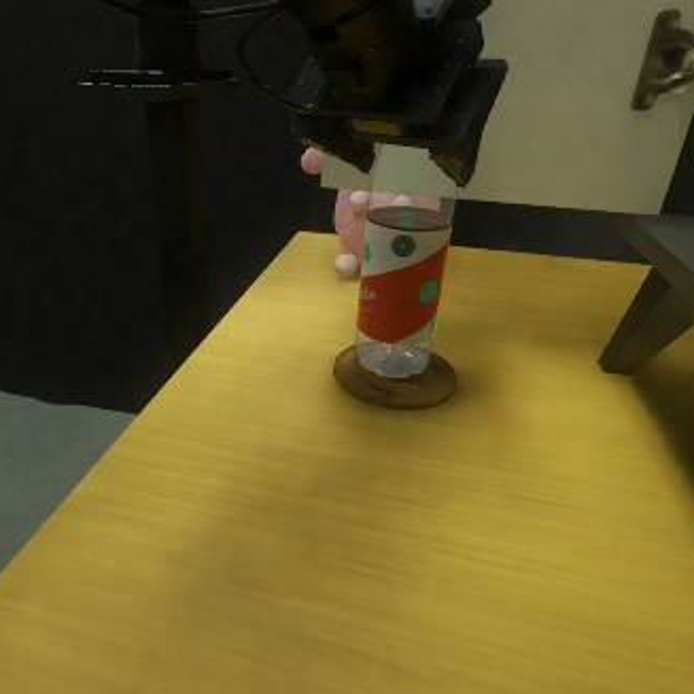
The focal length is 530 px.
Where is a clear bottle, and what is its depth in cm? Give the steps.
Pixel: (400, 204)
Edges: (363, 256), (445, 268)
Apparent span = √((445 - 363)² + (268 - 256)²) = 83 px
True span ≈ 6.1 cm
Distance from the camera = focal length · true span / apparent span = 530 · 6.1 / 83 = 39.0 cm
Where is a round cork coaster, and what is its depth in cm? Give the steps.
Pixel: (417, 391)
Edges: (333, 372), (456, 386)
Apparent span = √((456 - 333)² + (386 - 372)²) = 124 px
True span ≈ 9.9 cm
Distance from the camera = focal length · true span / apparent span = 530 · 9.9 / 124 = 42.3 cm
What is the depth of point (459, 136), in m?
0.282
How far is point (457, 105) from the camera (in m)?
0.292
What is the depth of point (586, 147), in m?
0.390
